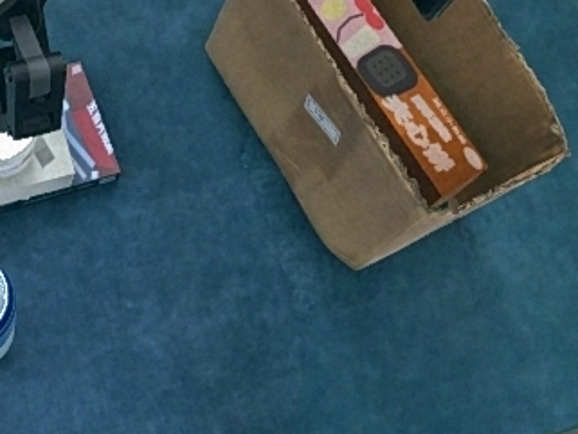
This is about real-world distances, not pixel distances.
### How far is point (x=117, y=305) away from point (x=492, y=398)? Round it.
About 31 centimetres.

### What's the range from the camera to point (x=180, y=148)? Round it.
About 70 centimetres.

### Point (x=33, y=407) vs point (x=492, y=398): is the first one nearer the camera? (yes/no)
Yes.

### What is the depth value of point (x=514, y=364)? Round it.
About 73 centimetres.

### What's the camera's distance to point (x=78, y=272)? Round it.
About 64 centimetres.

